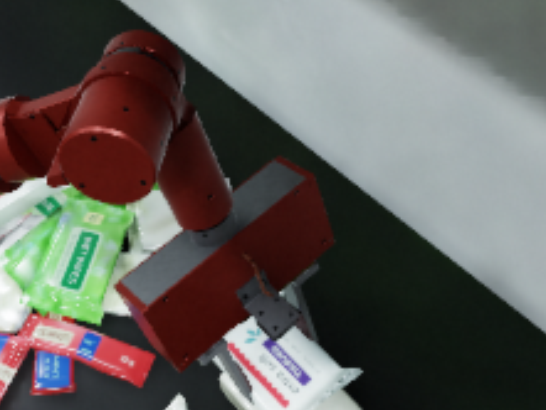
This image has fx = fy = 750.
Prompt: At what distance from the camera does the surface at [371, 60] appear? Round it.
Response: 0.72 metres.

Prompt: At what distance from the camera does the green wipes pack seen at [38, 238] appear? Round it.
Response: 0.85 metres.

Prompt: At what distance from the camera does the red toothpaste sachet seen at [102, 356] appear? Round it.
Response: 0.78 metres.

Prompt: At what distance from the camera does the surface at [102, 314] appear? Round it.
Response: 0.80 metres.

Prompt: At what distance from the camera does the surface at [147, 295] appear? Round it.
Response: 0.52 metres.

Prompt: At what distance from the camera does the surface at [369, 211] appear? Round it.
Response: 0.87 metres.

